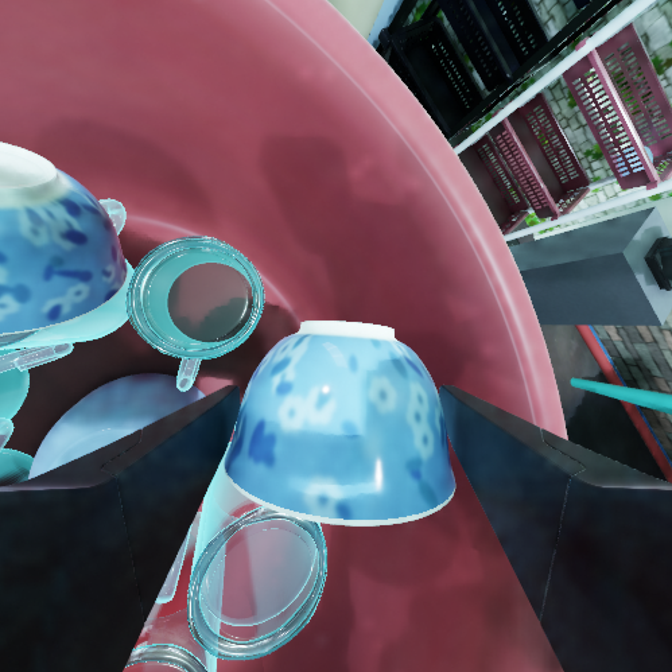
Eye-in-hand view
### which one is more distant the black rack at (486, 34) or the cup at (175, 305)
(1) the cup
(2) the black rack
2

### At what distance from the camera does point (76, 12) appear?
(1) 16 centimeters
(2) 8 centimeters
(3) 34 centimeters
2

### What's the depth of the blue patterned bowl at (371, 462) in this frame?
(1) 15 centimeters
(2) 7 centimeters
(3) 4 centimeters
(4) 2 centimeters
2

### Depth estimate for point (502, 201), please.
(1) 120 centimeters
(2) 499 centimeters
(3) 310 centimeters
(4) 192 centimeters
1

### I'd like the distance from the camera to point (18, 667).
(1) 3 centimeters
(2) 4 centimeters
2

### nearer the camera? point (558, 59) or point (428, 334)
(1) point (558, 59)
(2) point (428, 334)
2

### What's the distance to point (313, 423) from the camera position?
(1) 3 centimeters
(2) 16 centimeters
(3) 8 centimeters
(4) 36 centimeters
3

